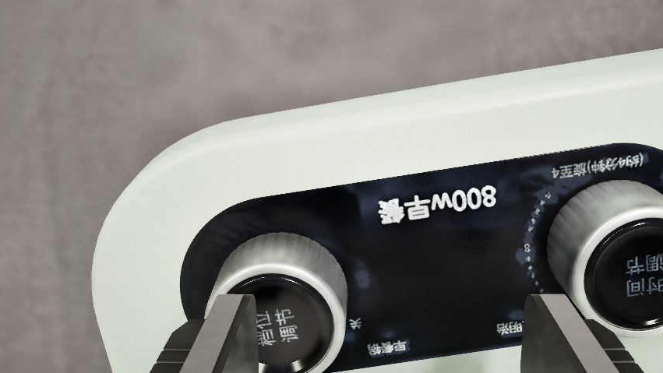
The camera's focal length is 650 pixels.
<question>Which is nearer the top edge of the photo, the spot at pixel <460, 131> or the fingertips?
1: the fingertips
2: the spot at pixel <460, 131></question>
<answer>2</answer>
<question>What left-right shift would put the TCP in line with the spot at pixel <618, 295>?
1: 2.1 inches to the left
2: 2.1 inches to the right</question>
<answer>2</answer>
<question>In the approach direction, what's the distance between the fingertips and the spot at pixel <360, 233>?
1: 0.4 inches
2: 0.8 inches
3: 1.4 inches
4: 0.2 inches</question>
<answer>3</answer>
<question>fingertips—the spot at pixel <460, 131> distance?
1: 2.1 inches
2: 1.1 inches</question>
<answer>1</answer>
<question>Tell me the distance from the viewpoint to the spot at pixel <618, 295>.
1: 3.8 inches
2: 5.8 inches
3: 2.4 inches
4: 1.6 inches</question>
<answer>2</answer>
